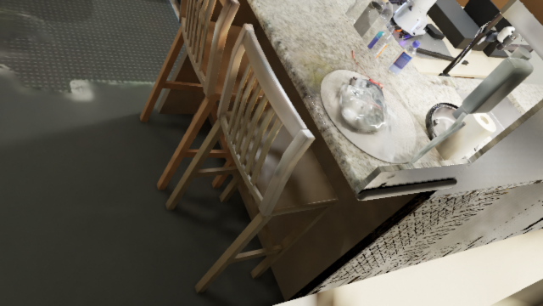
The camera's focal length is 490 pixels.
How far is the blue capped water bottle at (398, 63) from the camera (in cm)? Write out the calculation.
True size ~ 15.2 cm
Edge pixels: (390, 73), (413, 47)
Apparent size = sqrt((413 - 390)**2 + (73 - 47)**2) = 35 px
Depth = focal length * true size / apparent size = 490 * 15.2 / 35 = 212.8 cm
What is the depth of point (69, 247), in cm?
201.1
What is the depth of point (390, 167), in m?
1.42
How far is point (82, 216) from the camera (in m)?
2.12
